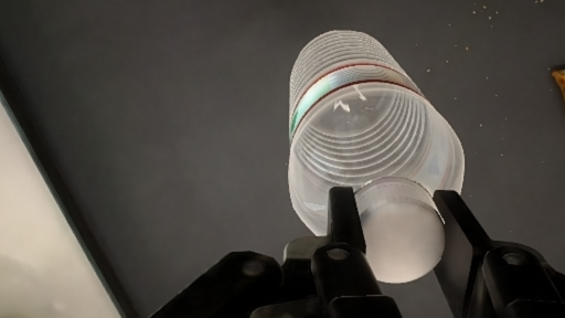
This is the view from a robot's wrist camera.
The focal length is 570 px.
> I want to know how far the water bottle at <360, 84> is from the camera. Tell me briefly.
7.9 in.
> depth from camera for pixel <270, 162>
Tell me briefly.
16.4 in or so.
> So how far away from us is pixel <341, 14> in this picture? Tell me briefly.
14.9 in from the camera.
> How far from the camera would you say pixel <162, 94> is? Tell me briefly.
Approximately 15.6 in.
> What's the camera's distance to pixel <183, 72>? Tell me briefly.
Depth: 15.4 in.
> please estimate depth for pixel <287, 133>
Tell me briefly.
16.1 in from the camera.
